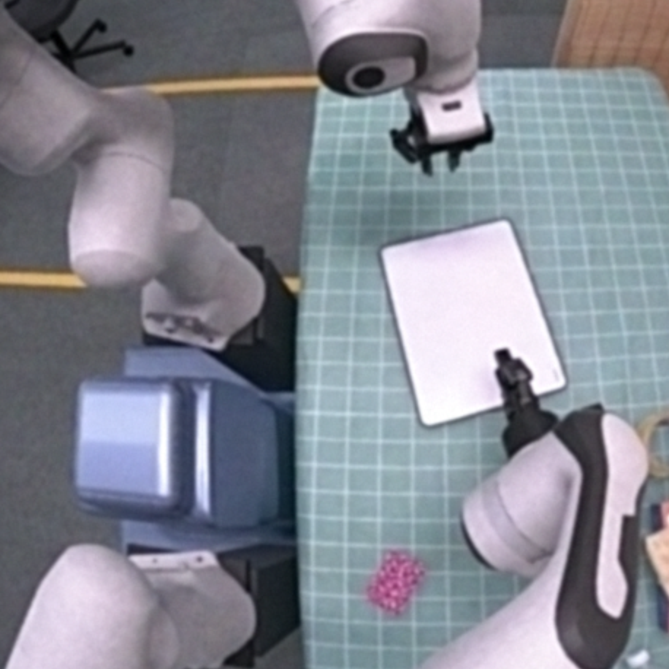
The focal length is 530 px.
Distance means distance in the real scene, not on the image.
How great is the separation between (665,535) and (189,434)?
2.372 feet

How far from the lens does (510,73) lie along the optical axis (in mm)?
927

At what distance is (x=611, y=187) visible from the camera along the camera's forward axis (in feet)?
2.67

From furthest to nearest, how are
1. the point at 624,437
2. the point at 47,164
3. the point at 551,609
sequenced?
the point at 47,164 → the point at 624,437 → the point at 551,609

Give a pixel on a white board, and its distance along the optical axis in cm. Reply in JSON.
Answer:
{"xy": [455, 335], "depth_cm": 78.8}

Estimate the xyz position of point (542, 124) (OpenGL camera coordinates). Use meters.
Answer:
(0.381, 0.387, -0.877)

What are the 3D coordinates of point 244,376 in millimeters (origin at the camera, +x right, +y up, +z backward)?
(-191, -90, -1128)

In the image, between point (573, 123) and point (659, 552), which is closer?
point (659, 552)

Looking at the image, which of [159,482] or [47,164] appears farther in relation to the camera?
[159,482]

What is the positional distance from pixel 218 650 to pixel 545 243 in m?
0.79

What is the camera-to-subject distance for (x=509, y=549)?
41.5cm

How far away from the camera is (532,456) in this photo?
0.42 meters

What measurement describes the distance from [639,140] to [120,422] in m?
1.04

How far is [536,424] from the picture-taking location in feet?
1.84

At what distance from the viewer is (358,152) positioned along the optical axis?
928 millimetres

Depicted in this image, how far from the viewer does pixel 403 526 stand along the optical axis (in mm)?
725

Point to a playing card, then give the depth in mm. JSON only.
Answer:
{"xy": [399, 587], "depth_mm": 698}

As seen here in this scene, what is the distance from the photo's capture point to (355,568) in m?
0.72

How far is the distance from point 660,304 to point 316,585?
68.4 cm
